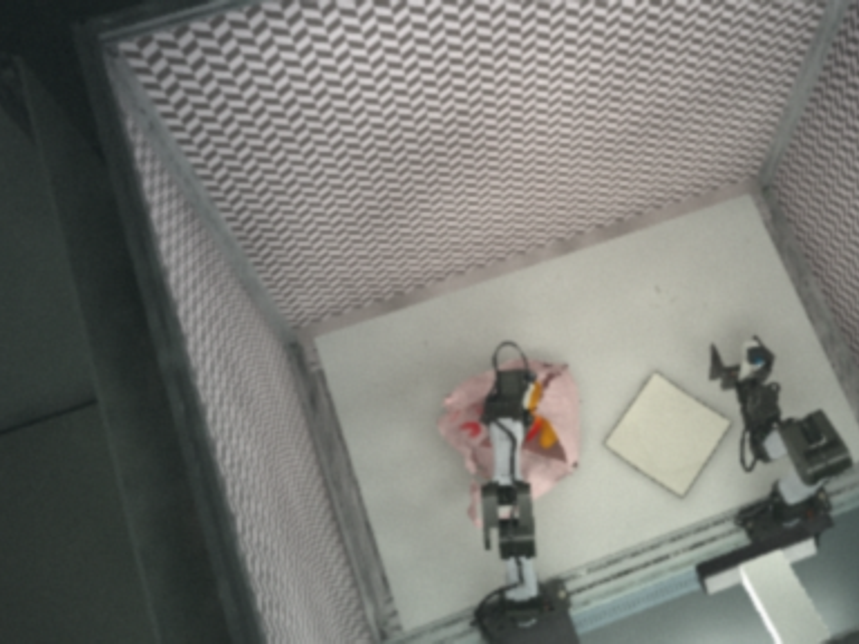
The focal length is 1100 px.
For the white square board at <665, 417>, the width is 0.21 meters.
